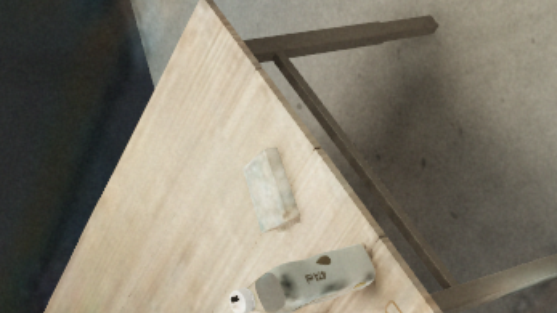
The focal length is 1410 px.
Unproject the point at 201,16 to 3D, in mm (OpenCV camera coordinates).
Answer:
(-110, -199, 2011)

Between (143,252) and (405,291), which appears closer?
(405,291)

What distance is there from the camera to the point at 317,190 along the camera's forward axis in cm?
188.6

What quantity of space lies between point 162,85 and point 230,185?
0.649ft

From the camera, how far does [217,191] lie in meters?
2.05

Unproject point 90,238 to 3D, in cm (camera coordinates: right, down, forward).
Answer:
(-31.1, 13.5, 232.5)

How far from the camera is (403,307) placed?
70.81 inches

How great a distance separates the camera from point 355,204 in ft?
6.02

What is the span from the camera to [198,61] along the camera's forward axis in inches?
80.04

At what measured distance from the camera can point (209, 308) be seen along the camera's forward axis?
6.925ft

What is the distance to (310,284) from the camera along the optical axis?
5.733 feet

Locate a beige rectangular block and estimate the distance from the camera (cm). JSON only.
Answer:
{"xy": [281, 199], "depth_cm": 190.7}

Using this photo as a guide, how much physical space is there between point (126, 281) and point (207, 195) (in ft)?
0.94

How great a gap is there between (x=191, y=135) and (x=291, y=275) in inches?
15.99

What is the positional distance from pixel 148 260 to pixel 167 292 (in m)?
0.06

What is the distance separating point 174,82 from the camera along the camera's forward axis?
2.08 metres

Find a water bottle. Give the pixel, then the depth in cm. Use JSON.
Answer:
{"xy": [357, 264], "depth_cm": 180.6}

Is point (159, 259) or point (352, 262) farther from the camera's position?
point (159, 259)

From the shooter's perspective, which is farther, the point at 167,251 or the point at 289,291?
the point at 167,251
